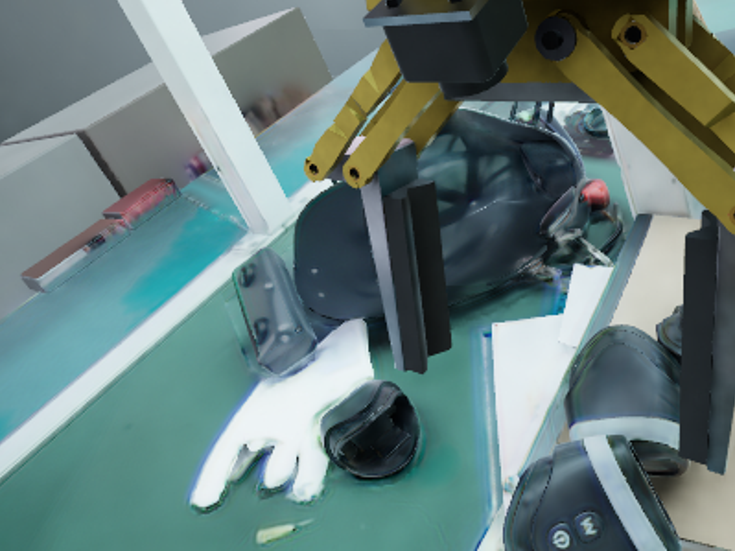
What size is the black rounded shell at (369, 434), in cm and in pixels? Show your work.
Actual span ≈ 5.5 cm
Opposite edges: (335, 464), (410, 401)
Span in pixels = √((410 - 335)² + (464 - 401)²) = 98 px
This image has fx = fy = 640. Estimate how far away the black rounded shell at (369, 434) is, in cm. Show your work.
Distance = focal length · actual span / span in pixels = 640 · 5.5 / 98 = 35.9 cm
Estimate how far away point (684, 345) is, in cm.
16.7
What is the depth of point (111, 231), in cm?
86.5
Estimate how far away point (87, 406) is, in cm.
54.7
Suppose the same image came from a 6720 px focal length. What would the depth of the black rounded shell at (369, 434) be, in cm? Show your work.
Distance = focal length · actual span / span in pixels = 6720 · 5.5 / 98 = 377.1 cm
